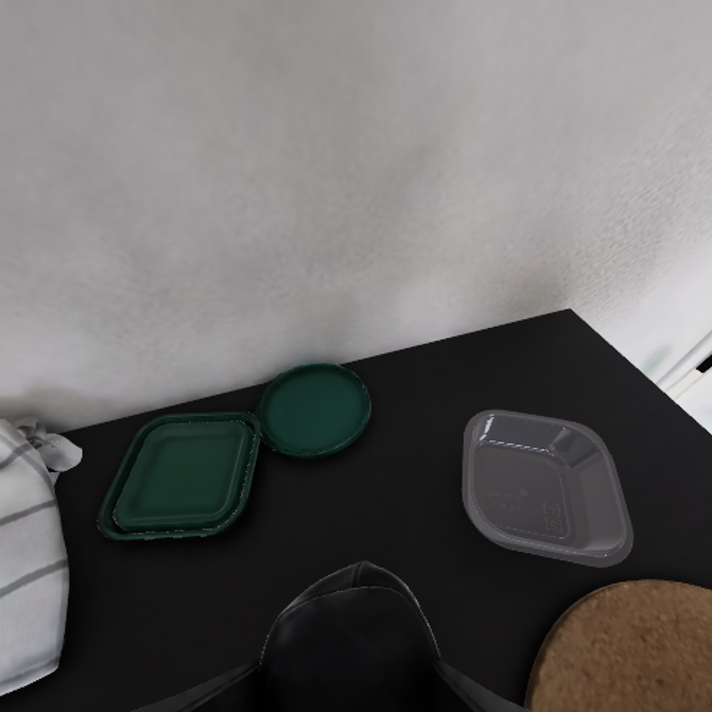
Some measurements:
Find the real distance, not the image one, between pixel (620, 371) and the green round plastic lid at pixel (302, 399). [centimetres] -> about 27.5 cm
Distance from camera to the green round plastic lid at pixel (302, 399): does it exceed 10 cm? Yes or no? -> yes
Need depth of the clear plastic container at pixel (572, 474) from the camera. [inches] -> about 8.4 in
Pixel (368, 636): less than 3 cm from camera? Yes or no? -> no
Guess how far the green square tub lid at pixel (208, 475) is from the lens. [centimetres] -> about 22.5 cm
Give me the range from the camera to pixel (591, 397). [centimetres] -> about 26.1 cm
